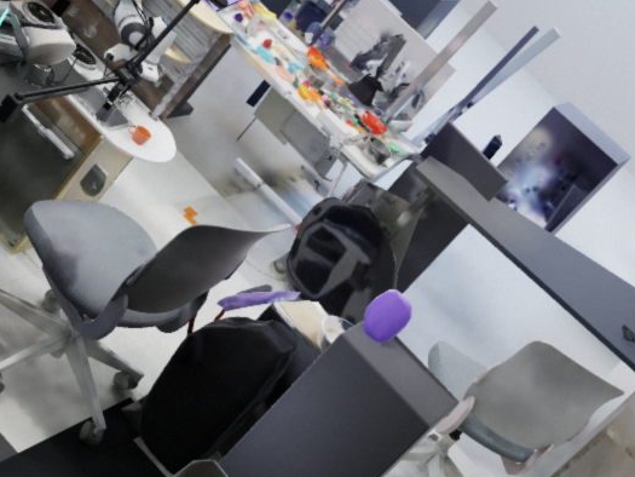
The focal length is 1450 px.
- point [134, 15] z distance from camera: 4.5 m
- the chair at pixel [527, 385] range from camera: 5.0 m
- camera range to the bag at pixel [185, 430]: 4.5 m
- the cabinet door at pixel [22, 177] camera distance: 4.8 m
